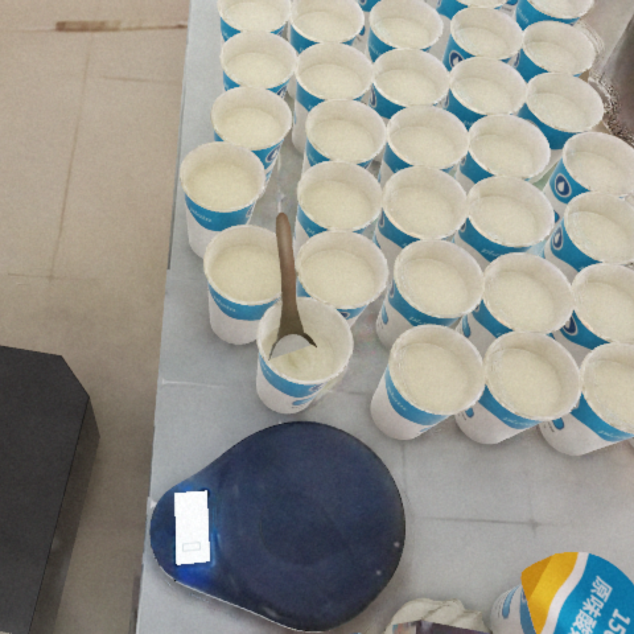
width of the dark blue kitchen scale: 16.0 cm
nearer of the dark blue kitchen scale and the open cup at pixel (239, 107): the dark blue kitchen scale
